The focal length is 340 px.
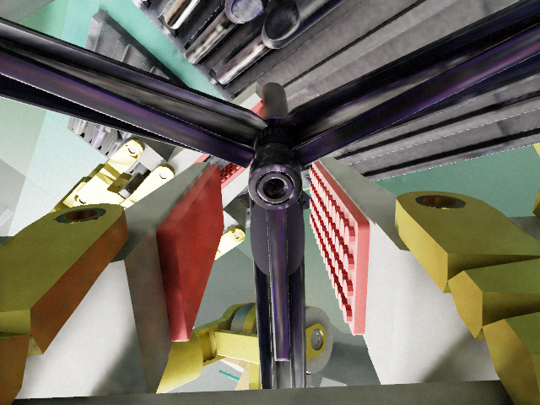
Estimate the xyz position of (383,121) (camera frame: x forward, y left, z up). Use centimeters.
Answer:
(10.8, -3.6, 2.5)

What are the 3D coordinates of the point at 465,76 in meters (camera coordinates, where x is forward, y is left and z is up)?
(0.097, -0.055, 0.036)

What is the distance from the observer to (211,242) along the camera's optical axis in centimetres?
8.8

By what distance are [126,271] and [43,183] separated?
1.298m

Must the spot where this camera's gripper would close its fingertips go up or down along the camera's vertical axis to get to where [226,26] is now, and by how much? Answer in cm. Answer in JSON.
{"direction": "up", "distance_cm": 16.1}

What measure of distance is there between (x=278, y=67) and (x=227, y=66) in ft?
0.176

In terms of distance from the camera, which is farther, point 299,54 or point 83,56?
point 299,54

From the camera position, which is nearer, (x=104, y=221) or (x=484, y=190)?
(x=104, y=221)

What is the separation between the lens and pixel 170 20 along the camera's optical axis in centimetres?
33.9

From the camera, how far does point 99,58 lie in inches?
3.97

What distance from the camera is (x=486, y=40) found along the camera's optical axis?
0.318ft

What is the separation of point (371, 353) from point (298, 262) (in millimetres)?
94

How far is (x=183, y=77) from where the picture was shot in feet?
1.454

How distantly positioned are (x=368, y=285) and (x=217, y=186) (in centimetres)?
5.8

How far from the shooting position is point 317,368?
403 mm

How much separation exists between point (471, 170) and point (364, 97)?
1369mm

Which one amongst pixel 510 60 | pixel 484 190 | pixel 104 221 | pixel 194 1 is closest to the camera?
pixel 104 221

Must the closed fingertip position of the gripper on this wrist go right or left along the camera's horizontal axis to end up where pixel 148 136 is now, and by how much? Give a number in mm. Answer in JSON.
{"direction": "left", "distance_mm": 41}

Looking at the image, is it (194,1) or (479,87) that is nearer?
(479,87)

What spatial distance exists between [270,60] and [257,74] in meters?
0.026

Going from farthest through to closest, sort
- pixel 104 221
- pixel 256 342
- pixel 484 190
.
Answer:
pixel 484 190 → pixel 256 342 → pixel 104 221

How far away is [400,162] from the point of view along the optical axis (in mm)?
385

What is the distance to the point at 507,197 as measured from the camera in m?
1.307

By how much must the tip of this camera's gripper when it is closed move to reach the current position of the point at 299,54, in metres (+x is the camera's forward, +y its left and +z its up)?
(0.223, -0.030, 0.141)

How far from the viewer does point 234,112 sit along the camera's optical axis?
128 millimetres

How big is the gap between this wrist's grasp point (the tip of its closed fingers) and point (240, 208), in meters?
0.110

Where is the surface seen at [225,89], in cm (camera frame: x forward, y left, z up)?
(40.0, 5.1, 13.1)
